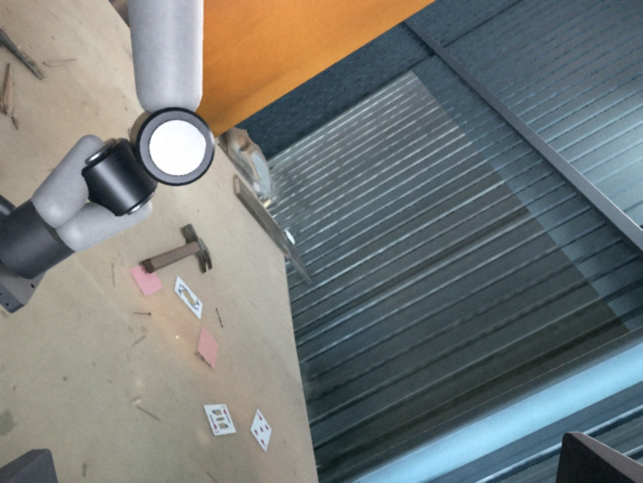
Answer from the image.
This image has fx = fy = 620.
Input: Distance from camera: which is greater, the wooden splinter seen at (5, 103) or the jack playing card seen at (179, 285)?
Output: the jack playing card
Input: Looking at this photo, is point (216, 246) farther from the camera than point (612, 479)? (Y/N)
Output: Y
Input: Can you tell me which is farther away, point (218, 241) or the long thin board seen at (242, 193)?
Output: the long thin board seen at (242, 193)
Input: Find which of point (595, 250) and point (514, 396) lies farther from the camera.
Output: point (595, 250)
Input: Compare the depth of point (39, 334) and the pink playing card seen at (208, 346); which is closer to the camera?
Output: point (39, 334)
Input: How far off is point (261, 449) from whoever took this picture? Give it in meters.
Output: approx. 1.2 m
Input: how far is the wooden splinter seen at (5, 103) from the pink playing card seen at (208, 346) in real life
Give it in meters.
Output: approx. 0.6 m
